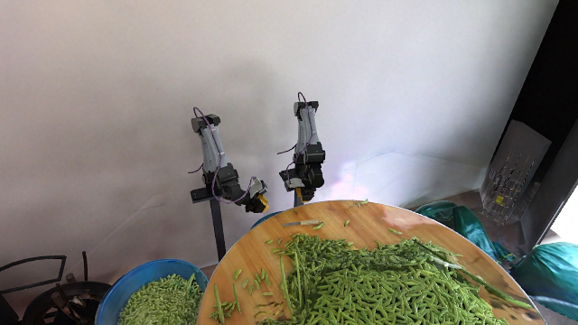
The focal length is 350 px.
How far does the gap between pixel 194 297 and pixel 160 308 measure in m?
0.140

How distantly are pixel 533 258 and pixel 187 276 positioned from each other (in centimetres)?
201.6

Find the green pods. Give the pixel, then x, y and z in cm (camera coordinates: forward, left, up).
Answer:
(219, 304), at (114.9, 23.2, -47.1)

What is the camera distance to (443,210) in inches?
99.36

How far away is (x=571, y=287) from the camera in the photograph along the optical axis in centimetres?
194.6

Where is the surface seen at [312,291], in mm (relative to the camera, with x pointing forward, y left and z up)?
(1184, -82, -439)

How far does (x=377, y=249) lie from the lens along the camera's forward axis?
1.411m

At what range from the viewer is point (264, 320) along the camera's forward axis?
3.787 ft

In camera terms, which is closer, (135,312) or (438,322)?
(438,322)

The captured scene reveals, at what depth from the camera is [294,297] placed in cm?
122.2

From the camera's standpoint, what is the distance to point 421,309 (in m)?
1.072

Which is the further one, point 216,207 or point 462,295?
point 216,207

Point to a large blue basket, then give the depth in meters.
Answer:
[110, 301], 1.370 meters

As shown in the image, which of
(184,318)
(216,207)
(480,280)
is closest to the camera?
(480,280)

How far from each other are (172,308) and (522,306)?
1.282 m

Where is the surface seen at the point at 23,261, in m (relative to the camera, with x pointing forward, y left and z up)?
(1.534, 1.173, -0.437)

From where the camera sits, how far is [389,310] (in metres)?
1.056

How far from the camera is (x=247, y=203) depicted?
1.425 metres

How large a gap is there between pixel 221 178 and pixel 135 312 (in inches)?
25.47
